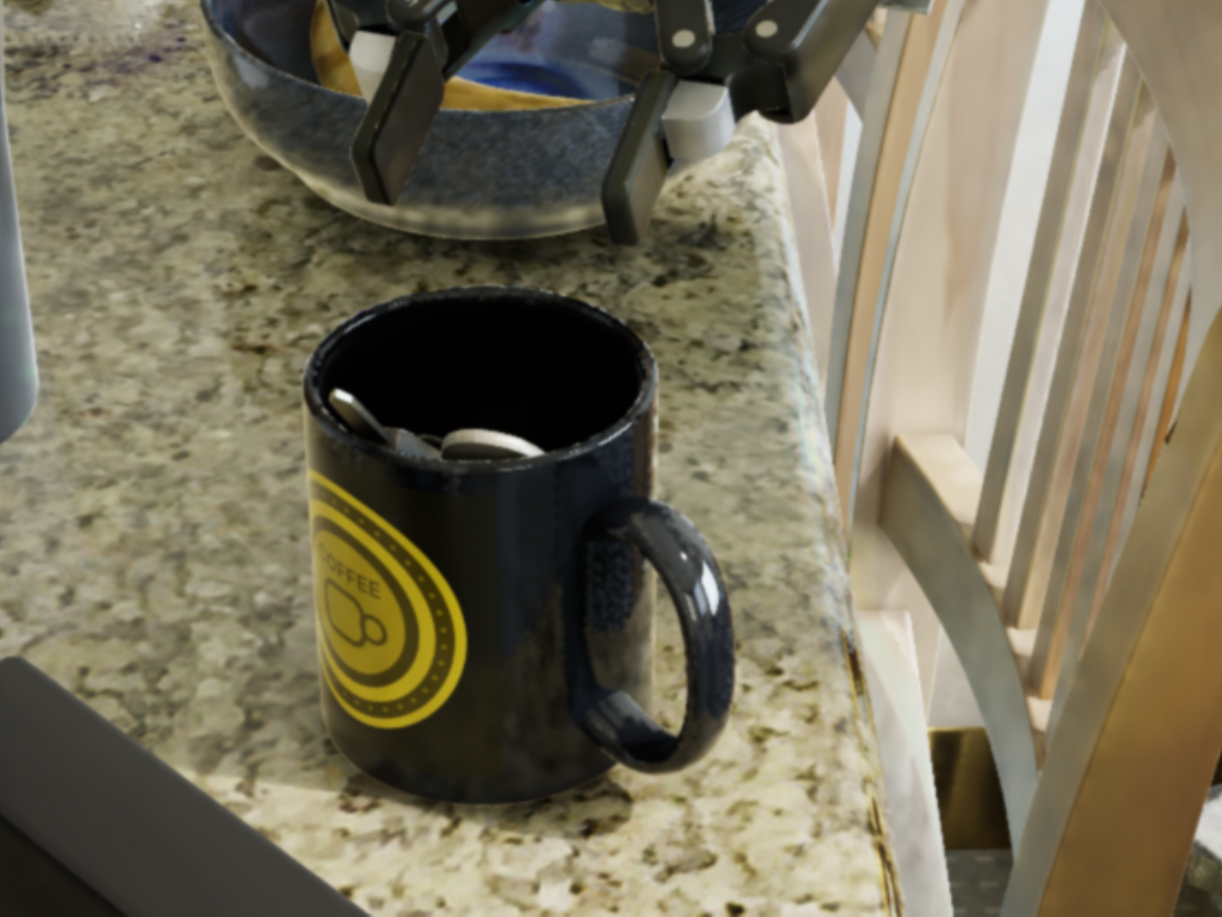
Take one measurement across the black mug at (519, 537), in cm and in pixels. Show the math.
Real size ≈ 12.5 cm
Edges: (504, 286), (535, 799)
Size in the image = √((535 − 504)² + (799 − 286)²) = 514 px
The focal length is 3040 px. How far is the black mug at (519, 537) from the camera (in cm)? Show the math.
Distance from the camera = focal length × real size ÷ size in the image = 3040 × 12.5 ÷ 514 = 73.9 cm
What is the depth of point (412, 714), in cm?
71.4
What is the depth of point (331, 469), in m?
0.69
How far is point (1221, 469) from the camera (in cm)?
80.5
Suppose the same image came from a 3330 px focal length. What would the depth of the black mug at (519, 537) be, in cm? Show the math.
Distance from the camera = focal length × real size ÷ size in the image = 3330 × 12.5 ÷ 514 = 81.0 cm
